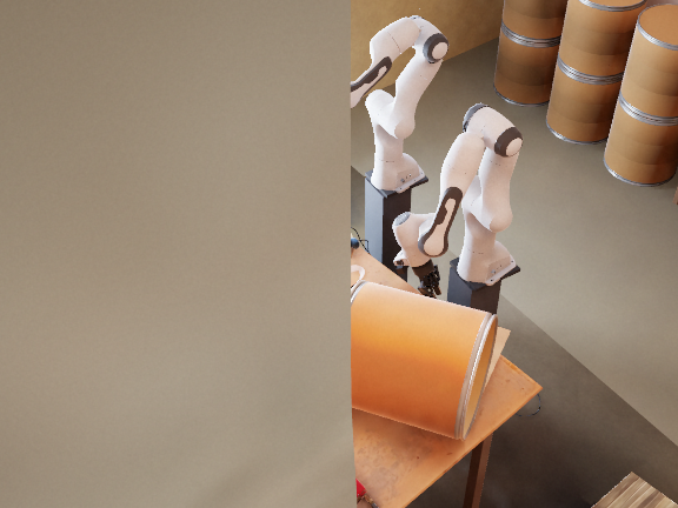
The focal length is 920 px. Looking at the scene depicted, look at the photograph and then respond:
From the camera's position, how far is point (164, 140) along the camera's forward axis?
138.1 centimetres

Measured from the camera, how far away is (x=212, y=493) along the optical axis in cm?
205.8

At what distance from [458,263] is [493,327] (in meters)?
0.535

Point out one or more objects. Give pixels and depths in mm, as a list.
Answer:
- orange-brown drum [404,331]: 2717 mm

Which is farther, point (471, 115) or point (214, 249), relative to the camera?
point (471, 115)

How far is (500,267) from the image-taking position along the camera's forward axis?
339.7 cm

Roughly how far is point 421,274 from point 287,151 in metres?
1.672

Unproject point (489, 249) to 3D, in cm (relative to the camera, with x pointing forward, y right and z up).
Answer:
(328.8, 53.8, 1.5)

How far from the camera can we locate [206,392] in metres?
1.821

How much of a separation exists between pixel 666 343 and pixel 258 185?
3.144 metres

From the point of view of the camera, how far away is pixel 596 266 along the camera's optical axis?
4.541 meters

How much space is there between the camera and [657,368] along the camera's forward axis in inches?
161.08

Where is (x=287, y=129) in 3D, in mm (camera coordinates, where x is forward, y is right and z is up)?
(1527, -84, 205)

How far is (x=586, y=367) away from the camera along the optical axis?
161.48 inches

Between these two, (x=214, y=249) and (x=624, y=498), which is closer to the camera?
(x=214, y=249)

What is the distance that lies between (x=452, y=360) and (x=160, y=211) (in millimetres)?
1394

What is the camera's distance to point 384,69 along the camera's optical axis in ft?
10.787

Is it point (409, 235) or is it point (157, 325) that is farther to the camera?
point (409, 235)
